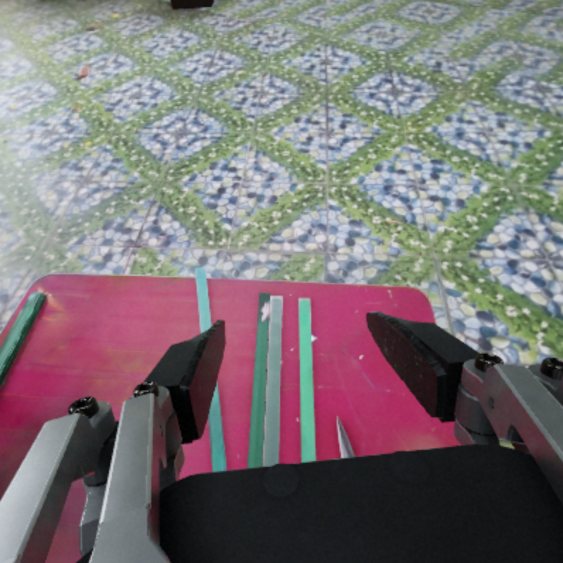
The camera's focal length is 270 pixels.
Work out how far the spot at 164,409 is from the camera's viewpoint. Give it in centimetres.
About 6.1cm.
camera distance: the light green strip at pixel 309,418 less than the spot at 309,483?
no
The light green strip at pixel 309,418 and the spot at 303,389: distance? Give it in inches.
Roughly 1.3in in a straight line.
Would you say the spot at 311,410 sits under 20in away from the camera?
yes
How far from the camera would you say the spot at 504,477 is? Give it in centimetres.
Estimated at 3.7cm.
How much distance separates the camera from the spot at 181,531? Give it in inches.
Somewhere near 1.3in.
